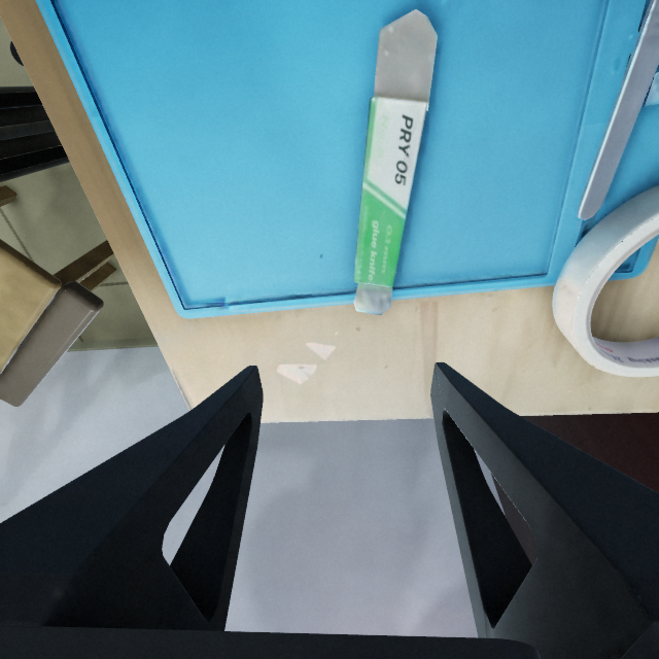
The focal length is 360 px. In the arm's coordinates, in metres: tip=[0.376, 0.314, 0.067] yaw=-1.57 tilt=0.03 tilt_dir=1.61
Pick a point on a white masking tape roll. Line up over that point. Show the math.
White masking tape roll: pixel (645, 210)
Where the gripper would land: (349, 265)
Error right in the image: about 0.124 m
Error up in the image: about 0.028 m
Image right, in the arm's axes = (cos(yaw), sin(yaw)) = (cos(-1.57), sin(-1.57)) = (0.001, -1.000)
Image up, in the arm's axes = (-sin(yaw), cos(yaw)) = (1.000, 0.001)
Move = error right * image right + error up * image up = 0.124 * (0.001, -1.000) + 0.028 * (1.000, 0.001) = (0.028, -0.124) m
Target = tip + move = (0.376, 0.314) + (0.028, -0.124) = (0.404, 0.190) m
Distance to move = sqrt(0.028^2 + (-0.124)^2) = 0.127 m
Lined up before moving (within 0.02 m)? 0.127 >= 0.02, so no
